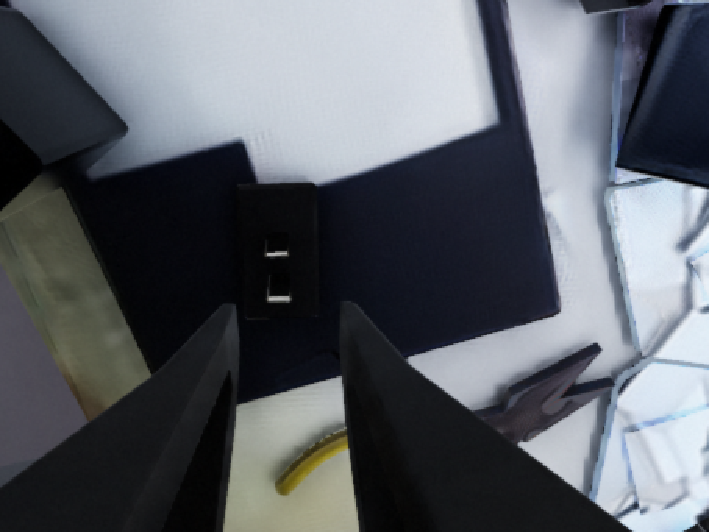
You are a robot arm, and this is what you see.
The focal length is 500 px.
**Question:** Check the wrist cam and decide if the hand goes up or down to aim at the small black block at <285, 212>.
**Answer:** Up.

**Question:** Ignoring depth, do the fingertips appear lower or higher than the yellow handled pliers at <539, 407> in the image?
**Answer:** Higher.

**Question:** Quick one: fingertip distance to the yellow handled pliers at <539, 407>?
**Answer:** 10.8 cm.

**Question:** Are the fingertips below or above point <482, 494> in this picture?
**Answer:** Above.

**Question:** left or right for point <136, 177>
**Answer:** Left.

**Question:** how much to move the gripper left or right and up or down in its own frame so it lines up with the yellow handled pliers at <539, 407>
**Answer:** Right: 8.4 cm, then down: 6.2 cm.

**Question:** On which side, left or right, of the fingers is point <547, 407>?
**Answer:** Right.

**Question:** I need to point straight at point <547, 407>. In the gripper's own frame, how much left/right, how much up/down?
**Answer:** Right: 8.7 cm, then down: 6.2 cm.

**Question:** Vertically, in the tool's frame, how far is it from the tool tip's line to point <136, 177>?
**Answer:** Up: 1.8 cm.

